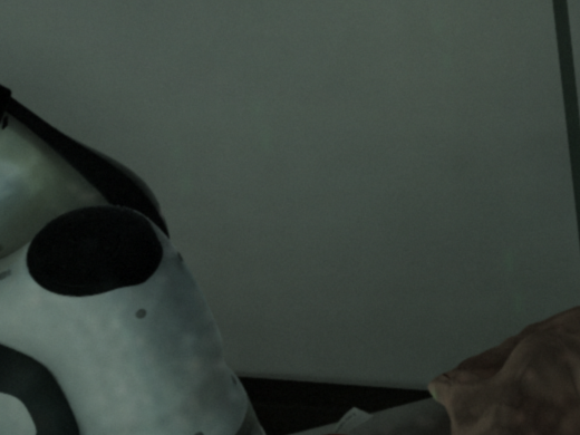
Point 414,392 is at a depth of 353 centimetres.
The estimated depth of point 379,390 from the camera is 354 centimetres.
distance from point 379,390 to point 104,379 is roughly 171 centimetres
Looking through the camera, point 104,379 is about 184 centimetres away.
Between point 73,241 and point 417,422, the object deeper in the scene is point 417,422.
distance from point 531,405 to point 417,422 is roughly 13 centimetres
